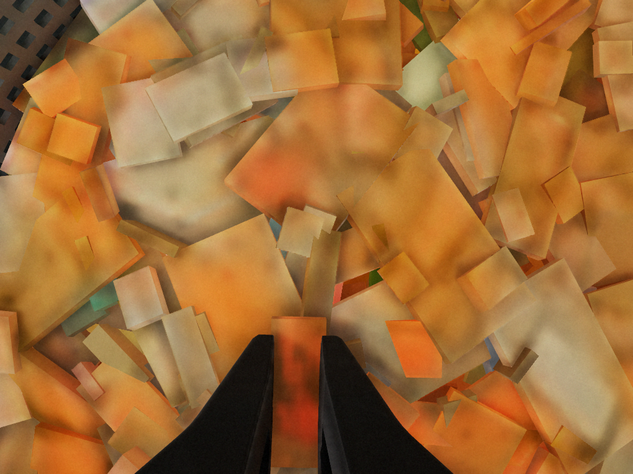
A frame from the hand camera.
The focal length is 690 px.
Please compute the straight-line distance between the spot at x=322, y=315 and the spot at x=167, y=362.
A) 3.1 centimeters
B) 1.7 centimeters
C) 0.9 centimeters
Answer: A
What's the distance from my viewpoint to the spot at x=322, y=315?
A) 12.6 centimeters
B) 7.1 centimeters
Answer: A
Looking at this photo, what's the depth of the spot at x=606, y=447?
A) 13.6 centimeters
B) 9.2 centimeters
C) 20.1 centimeters
D) 6.2 centimeters
Answer: A
Range to the spot at x=167, y=362?
A) 6.1 centimeters
B) 13.1 centimeters
C) 2.9 centimeters
D) 27.8 centimeters
Answer: B
Depth estimate for the spot at x=493, y=77, please.
A) 23.8 centimeters
B) 14.6 centimeters
Answer: B
Is the spot at x=610, y=466 less than 7.6 centimeters out from the lens?
A) No
B) Yes
Answer: A
Give me the direct distance from the spot at x=106, y=209 to the spot at x=606, y=447.
A) 77.4 centimeters
B) 20.8 centimeters
C) 40.1 centimeters
D) 10.8 centimeters
Answer: D
